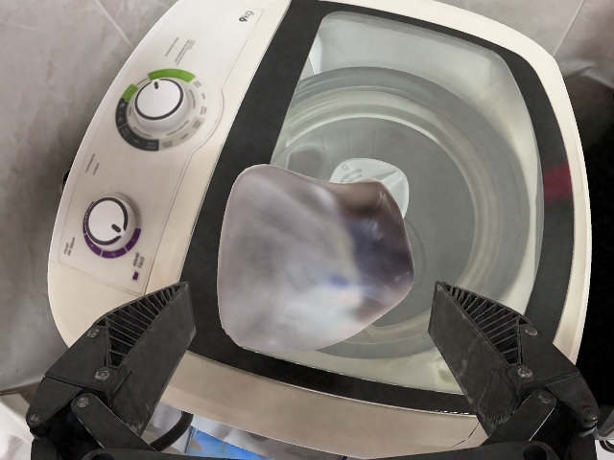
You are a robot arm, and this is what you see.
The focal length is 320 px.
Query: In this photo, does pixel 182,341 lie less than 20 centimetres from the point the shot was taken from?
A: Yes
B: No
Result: A
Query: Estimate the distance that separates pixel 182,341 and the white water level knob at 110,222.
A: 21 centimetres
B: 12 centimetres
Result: A
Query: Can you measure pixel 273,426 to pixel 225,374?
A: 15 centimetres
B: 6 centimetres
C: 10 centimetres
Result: B
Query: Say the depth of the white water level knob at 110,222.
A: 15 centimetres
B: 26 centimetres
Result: B
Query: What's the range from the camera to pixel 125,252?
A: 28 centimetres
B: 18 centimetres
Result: A
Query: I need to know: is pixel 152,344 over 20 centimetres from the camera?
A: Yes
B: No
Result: B
